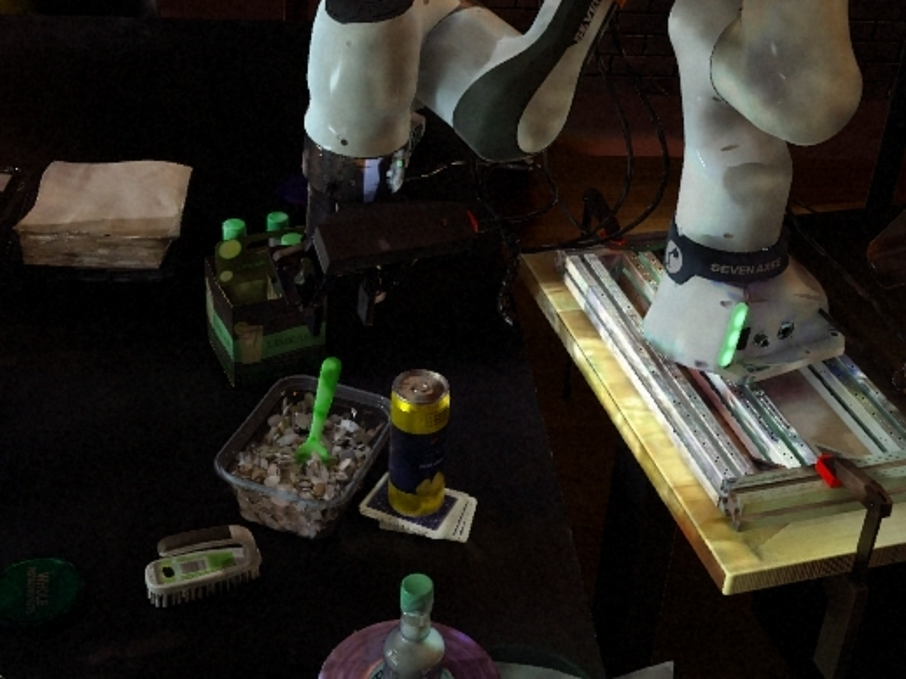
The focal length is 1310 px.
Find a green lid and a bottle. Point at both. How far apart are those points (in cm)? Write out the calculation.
Green lid: pixel (56, 578), depth ≈ 121.8 cm
Bottle: pixel (425, 650), depth ≈ 104.0 cm
Difference across the image ≈ 35.1 cm
Depth difference = 121.8 − 104.0 = 17.8 cm
Distance = √(difference across the image² + depth difference²) = √(35.1² + 17.8²) = 39.4 cm
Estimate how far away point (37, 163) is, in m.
1.922
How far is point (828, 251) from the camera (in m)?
1.697
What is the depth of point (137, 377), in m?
1.498
